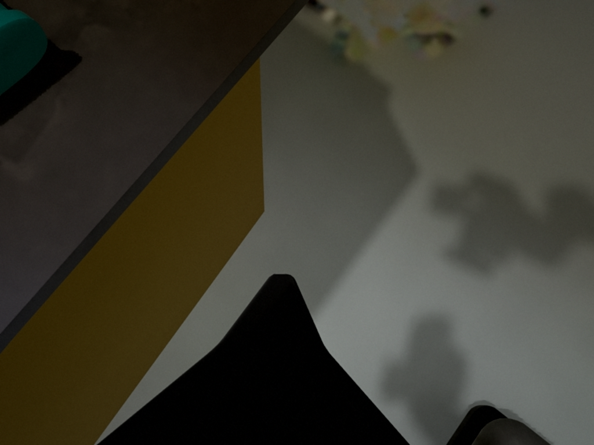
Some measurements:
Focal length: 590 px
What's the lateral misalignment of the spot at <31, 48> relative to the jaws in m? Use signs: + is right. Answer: -0.112
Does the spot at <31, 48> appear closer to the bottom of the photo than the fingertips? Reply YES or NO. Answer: NO
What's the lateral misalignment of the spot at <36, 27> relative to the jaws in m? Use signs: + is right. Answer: -0.108
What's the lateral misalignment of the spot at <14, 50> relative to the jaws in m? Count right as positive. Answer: -0.116
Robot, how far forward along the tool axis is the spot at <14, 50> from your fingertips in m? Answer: 0.148
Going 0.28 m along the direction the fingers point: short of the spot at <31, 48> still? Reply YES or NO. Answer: NO
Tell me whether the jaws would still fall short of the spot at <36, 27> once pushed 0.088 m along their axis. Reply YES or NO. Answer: YES
